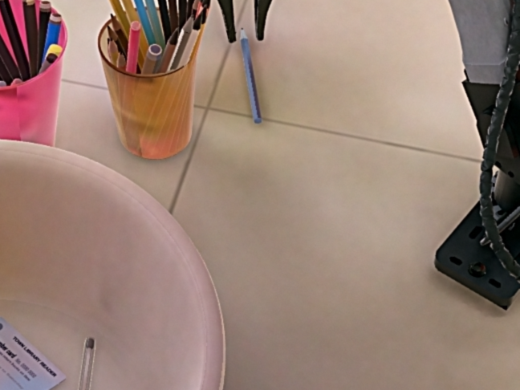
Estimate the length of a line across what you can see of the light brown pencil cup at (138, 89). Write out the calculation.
Real size ≈ 7.5 cm
Edge pixels: (107, 87), (194, 93)
Apparent size = √((194 - 107)² + (93 - 87)²) = 87 px
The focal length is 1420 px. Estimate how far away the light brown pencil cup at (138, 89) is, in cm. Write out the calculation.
Distance from the camera = focal length · real size / apparent size = 1420 · 7.5 / 87 = 122.4 cm
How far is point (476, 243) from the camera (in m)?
1.151
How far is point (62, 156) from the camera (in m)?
1.072
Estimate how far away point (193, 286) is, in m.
0.990
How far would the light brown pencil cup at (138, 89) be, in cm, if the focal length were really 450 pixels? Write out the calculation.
Distance from the camera = focal length · real size / apparent size = 450 · 7.5 / 87 = 38.8 cm
